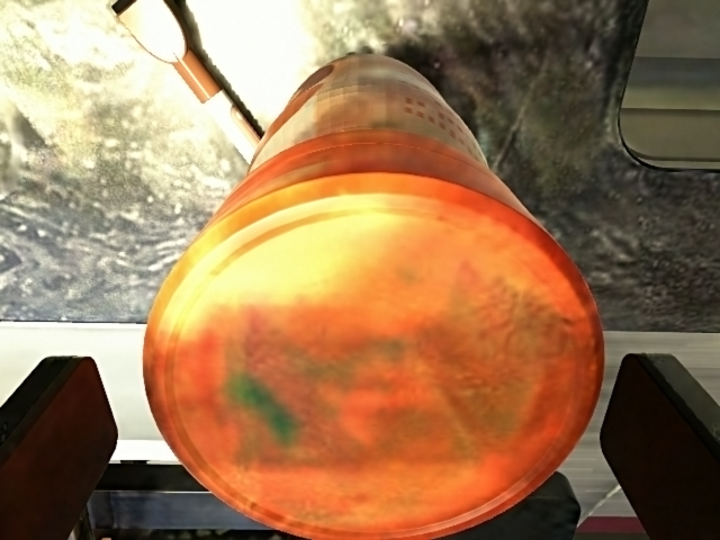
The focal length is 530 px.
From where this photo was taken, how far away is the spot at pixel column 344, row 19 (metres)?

It's roughly 0.213 metres from the lens.

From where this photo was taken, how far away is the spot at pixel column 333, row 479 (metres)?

It's roughly 0.092 metres from the lens.

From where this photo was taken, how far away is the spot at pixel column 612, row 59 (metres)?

It's roughly 0.220 metres from the lens.

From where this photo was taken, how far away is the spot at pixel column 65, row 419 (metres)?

It's roughly 0.077 metres from the lens.

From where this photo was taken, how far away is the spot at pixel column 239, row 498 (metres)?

It's roughly 0.093 metres from the lens.

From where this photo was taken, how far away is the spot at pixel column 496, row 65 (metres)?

It's roughly 0.221 metres from the lens.

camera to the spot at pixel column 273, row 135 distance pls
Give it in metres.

0.133 metres, roughly.

